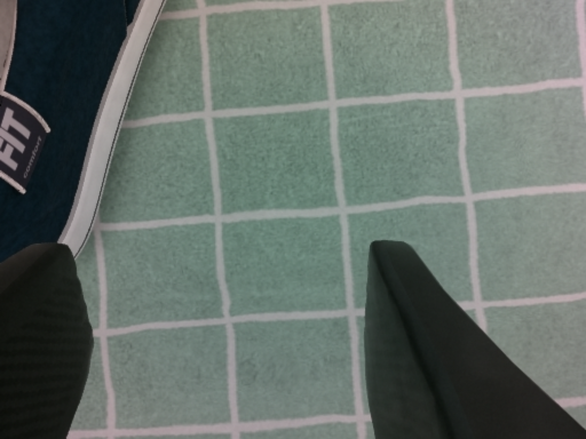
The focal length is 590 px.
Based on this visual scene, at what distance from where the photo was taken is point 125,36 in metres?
0.198

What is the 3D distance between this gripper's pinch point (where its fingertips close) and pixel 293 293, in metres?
0.132

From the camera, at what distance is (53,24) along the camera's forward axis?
16.6 centimetres

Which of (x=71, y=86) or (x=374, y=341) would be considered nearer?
(x=374, y=341)

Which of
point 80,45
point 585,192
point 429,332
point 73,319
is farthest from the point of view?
point 585,192

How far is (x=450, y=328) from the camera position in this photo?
6.4cm

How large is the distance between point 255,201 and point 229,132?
0.092 feet

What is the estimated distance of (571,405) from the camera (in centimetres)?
21.8

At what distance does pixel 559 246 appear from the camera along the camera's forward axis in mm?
218

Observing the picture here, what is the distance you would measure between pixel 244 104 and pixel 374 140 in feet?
0.166

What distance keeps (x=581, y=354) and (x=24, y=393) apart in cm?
20.3

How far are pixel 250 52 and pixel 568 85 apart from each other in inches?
4.66

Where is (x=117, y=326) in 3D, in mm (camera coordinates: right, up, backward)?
(-67, -41, -225)

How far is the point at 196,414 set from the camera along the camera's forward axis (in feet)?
0.733

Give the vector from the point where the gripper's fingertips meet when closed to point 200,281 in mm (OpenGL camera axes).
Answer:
(-24, -13, -132)

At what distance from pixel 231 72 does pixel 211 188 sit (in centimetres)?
4.4

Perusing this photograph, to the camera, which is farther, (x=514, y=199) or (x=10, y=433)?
(x=514, y=199)

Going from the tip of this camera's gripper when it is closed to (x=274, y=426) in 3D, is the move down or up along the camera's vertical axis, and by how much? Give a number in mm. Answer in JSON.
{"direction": "down", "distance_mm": 68}

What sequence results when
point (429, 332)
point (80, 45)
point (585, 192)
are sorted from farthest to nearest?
point (585, 192)
point (80, 45)
point (429, 332)

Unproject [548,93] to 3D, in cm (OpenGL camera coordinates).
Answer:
(9.4, 4.7, -21.8)

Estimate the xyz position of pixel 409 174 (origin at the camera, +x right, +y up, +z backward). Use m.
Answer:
(0.043, 0.017, -0.220)

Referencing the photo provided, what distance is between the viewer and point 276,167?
0.732ft

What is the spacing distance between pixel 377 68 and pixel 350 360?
11.0 centimetres

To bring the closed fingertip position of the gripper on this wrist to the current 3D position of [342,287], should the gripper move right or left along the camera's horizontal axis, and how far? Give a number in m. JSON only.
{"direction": "right", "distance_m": 0.029}

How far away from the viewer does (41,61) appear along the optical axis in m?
0.165

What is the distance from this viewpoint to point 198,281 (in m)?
0.223

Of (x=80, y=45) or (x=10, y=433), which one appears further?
(x=80, y=45)
